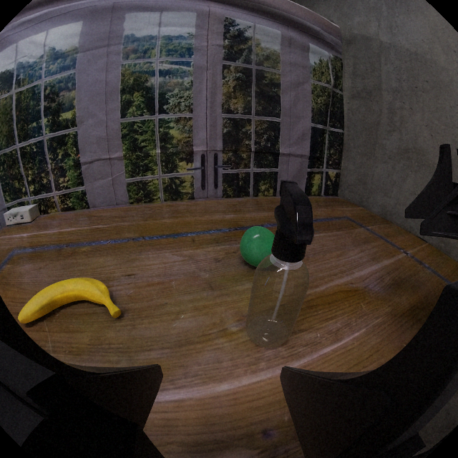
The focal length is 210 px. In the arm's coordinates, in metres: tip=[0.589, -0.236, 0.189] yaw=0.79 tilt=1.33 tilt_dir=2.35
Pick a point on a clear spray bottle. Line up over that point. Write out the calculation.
Clear spray bottle: pixel (282, 311)
Going straight down, the gripper lands at: (218, 411)
Error right in the image ≈ 0.058 m
Error up in the image ≈ 0.075 m
Image right, in the arm's axes = (cos(yaw), sin(yaw)) = (cos(0.79), sin(0.79)) = (0.704, 0.710)
Image up, in the arm's axes = (-sin(yaw), cos(yaw)) = (-0.710, 0.704)
Move = error right × image right + error up × image up = 0.058 × (0.704, 0.710) + 0.075 × (-0.710, 0.704) = (-0.012, 0.094) m
New position = tip + move = (0.589, -0.236) + (-0.012, 0.094) = (0.577, -0.142) m
Distance to move = √((-0.012)² + 0.094²) = 0.095 m
Lined up before the move (within 0.02 m)? 0.095 ≥ 0.02, so no
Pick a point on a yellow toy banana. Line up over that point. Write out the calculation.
Yellow toy banana: pixel (38, 303)
Going straight down, the gripper lands at: (218, 411)
Error right in the image ≈ -0.263 m
Error up in the image ≈ 0.073 m
Image right, in the arm's axes = (cos(yaw), sin(yaw)) = (cos(0.79), sin(0.79)) = (0.704, 0.710)
Image up, in the arm's axes = (-sin(yaw), cos(yaw)) = (-0.710, 0.704)
Move = error right × image right + error up × image up = -0.263 × (0.704, 0.710) + 0.073 × (-0.710, 0.704) = (-0.237, -0.135) m
New position = tip + move = (0.589, -0.236) + (-0.237, -0.135) = (0.352, -0.371) m
Distance to move = √((-0.237)² + (-0.135)²) = 0.273 m
Lined up before the move (within 0.02 m)? 0.273 ≥ 0.02, so no
